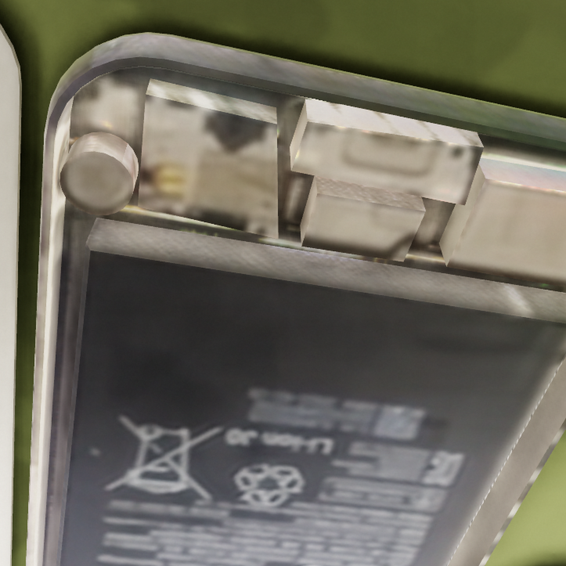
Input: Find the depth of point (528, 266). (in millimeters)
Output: 98mm
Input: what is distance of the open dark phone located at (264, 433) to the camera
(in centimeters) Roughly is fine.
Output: 11cm
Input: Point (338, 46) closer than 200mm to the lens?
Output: yep
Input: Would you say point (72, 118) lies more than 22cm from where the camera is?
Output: nope
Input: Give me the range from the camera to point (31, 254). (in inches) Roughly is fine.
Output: 4in
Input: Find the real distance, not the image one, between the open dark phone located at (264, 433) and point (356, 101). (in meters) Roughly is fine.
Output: 0.05m
